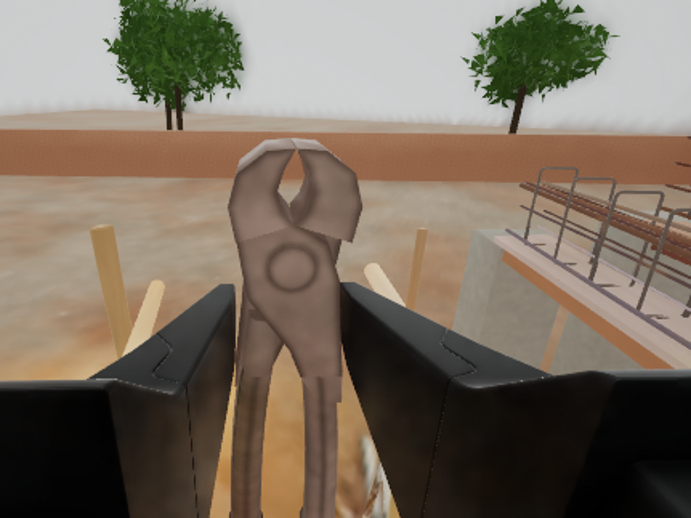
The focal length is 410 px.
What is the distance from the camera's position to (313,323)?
100 mm

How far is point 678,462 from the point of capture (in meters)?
0.04

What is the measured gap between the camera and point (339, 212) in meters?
0.09

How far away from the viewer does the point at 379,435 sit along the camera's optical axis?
0.285ft

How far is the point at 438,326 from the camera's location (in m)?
0.08

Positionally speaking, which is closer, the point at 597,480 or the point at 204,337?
the point at 597,480

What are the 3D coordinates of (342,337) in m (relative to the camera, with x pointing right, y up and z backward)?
(-0.003, -0.020, -0.106)

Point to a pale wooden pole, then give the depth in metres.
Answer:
(143, 327), 1.144 metres

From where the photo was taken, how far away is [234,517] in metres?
0.12

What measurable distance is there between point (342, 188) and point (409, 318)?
0.094ft

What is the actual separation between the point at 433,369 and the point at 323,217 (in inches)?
1.47

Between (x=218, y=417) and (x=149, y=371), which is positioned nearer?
(x=149, y=371)

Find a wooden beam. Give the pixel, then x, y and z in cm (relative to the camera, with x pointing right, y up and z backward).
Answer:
[648,360], at (58.7, -20.8, -103.5)

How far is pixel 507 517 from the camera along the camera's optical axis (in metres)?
0.05

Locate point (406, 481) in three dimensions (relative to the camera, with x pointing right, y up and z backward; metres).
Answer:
(0.008, -0.039, -0.077)

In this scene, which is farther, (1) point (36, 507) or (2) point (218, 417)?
(2) point (218, 417)

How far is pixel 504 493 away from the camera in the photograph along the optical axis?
0.177 ft

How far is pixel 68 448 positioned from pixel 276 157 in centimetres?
6.2

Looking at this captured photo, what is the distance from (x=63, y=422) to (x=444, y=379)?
0.161 ft
